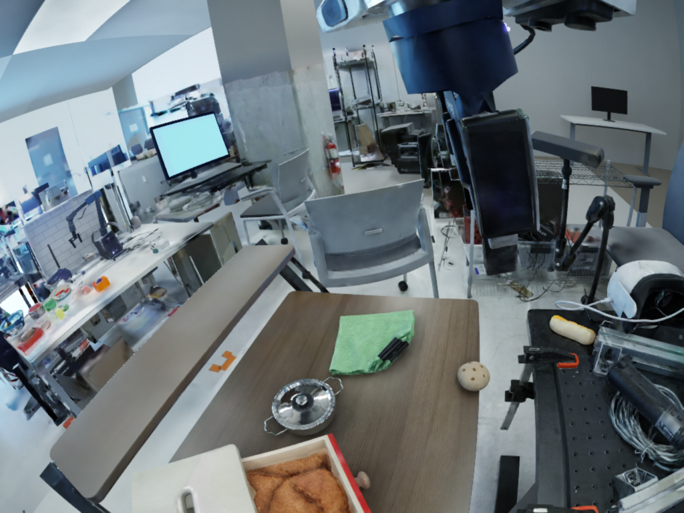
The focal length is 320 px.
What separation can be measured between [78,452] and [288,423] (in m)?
0.32

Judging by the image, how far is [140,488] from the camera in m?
0.26

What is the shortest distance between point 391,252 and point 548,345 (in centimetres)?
95.8

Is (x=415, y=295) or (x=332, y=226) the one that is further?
(x=415, y=295)

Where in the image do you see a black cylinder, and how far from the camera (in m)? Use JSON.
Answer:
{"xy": [660, 405], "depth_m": 0.245}

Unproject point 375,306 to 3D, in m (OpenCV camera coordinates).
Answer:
(0.073, 0.108, 0.692)

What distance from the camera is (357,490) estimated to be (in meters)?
0.28

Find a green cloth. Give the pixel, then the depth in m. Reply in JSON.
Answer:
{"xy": [365, 337], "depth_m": 0.595}

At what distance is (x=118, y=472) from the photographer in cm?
26.9

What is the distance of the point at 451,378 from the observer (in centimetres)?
48.6

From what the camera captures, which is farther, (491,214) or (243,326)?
(243,326)

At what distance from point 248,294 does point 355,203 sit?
2.235ft

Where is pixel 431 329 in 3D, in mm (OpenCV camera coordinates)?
(172, 141, 598)

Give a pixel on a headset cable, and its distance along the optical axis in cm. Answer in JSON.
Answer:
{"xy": [608, 300], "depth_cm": 41.0}

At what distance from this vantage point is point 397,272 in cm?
129.4

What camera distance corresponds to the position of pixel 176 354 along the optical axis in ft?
1.48

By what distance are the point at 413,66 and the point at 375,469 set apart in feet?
1.47

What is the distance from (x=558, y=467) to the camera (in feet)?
0.97

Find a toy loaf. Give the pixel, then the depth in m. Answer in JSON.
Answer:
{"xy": [563, 330], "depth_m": 0.486}

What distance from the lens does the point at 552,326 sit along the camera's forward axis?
505 millimetres

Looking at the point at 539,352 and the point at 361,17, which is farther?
the point at 539,352
